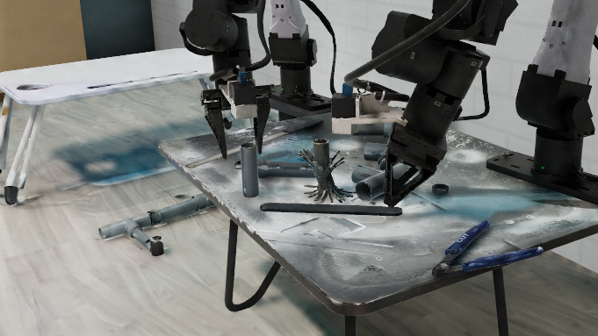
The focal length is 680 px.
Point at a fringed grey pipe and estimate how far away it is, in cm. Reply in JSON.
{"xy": [320, 147], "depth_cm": 88.2}
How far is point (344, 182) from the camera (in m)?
0.956
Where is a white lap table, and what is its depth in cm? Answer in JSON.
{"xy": [88, 77], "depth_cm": 175.0}
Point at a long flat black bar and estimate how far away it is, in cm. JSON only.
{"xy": [327, 210], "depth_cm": 85.1}
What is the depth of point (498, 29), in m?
0.756
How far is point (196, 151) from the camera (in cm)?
109.6
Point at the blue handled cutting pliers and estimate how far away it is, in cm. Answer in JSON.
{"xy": [519, 254], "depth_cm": 71.9}
